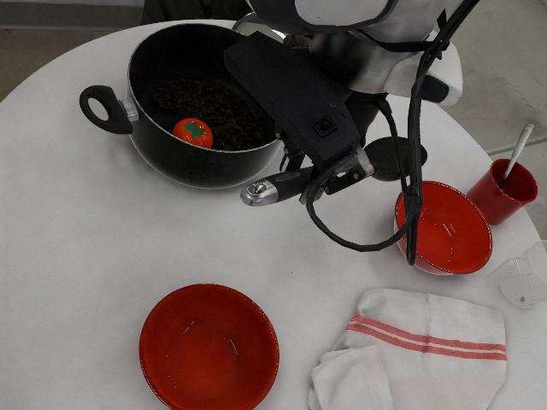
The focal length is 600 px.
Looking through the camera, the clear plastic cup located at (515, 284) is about 89.2 centimeters away.
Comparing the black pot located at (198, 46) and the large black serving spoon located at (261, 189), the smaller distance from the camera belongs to the large black serving spoon.
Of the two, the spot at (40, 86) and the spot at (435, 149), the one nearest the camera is the spot at (40, 86).
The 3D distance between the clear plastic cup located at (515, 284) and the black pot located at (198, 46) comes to 60.6 centimeters.
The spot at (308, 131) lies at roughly 44.3 centimeters from the camera.
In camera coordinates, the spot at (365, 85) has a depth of 47.7 centimeters.
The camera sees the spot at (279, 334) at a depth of 77.5 centimeters.
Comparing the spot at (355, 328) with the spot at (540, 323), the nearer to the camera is the spot at (355, 328).
